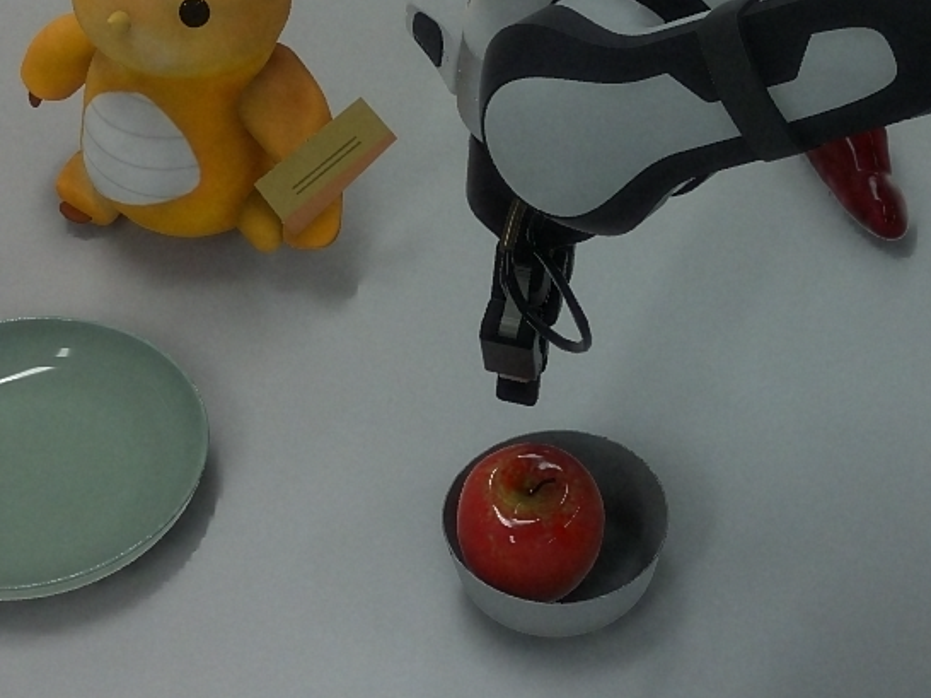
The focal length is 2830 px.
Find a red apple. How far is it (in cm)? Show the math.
Location: (517, 545)
Edge pixels: (459, 502), (601, 538)
Size in pixels = √((601 − 459)² + (538 − 502)²) = 146 px
True size ≈ 7.6 cm
Distance = focal length × true size ÷ size in pixels = 2830 × 7.6 ÷ 146 = 147.3 cm
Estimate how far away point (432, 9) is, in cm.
136.4
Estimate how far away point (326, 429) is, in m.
1.584
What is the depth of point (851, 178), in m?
1.697
